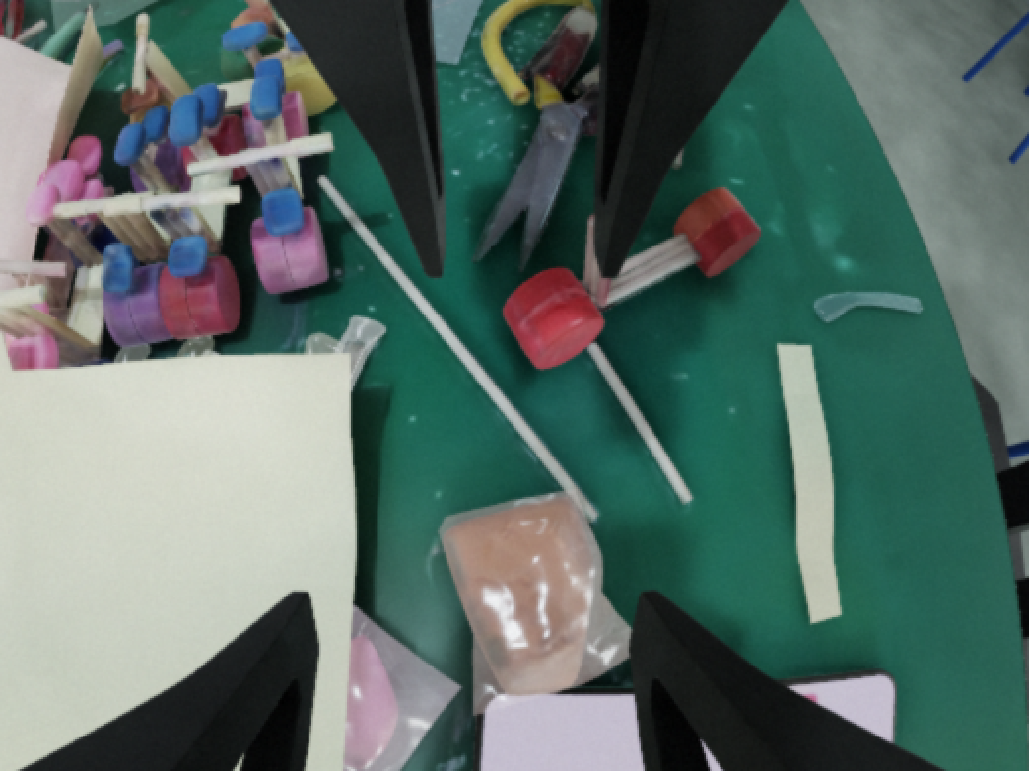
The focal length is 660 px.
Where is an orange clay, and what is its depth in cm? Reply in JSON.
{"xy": [519, 612], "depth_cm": 20.1}
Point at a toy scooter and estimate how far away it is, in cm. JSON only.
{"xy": [182, 294], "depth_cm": 24.2}
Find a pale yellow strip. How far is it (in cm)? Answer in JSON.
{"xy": [813, 448], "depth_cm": 23.5}
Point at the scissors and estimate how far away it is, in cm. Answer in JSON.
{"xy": [556, 135], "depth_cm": 28.9}
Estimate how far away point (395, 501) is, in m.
0.242
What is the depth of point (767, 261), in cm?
27.6
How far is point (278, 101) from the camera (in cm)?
24.6
